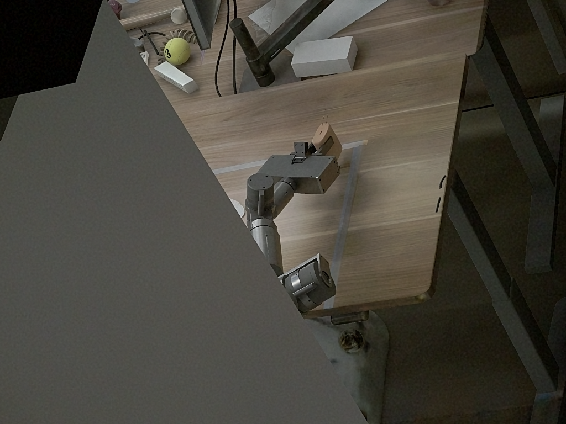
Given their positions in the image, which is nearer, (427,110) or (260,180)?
(260,180)

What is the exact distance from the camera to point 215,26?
504.6 centimetres

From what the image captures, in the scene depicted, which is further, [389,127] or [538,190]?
[538,190]

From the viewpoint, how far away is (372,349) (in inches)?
199.37

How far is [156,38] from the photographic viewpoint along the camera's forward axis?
16.792 feet

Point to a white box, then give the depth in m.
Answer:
(333, 59), 4.674 m

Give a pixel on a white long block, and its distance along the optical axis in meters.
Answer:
[166,70], 4.944 meters

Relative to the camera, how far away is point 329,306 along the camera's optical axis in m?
4.111

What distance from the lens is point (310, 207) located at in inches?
171.13

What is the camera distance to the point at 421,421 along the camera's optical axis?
4.967 m

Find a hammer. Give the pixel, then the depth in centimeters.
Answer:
[136,20], 515.3 centimeters

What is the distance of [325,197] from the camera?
4.349 meters

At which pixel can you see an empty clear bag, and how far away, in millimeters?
(262,12), 4975 millimeters

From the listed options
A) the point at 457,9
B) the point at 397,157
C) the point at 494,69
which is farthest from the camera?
the point at 494,69

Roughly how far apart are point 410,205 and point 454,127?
0.230m

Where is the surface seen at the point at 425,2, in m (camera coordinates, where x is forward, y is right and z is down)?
(4.760, 0.344, -0.507)

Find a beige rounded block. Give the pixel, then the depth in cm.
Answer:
[322,134], 433.7 cm

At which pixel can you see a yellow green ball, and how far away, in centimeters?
(176, 56), 494.7 centimeters

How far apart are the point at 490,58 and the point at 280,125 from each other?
700 millimetres

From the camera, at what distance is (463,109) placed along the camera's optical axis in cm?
572.6

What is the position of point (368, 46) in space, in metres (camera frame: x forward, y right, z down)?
(4.733, 0.207, -0.399)

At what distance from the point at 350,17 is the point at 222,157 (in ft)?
1.724

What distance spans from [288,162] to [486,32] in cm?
91.2
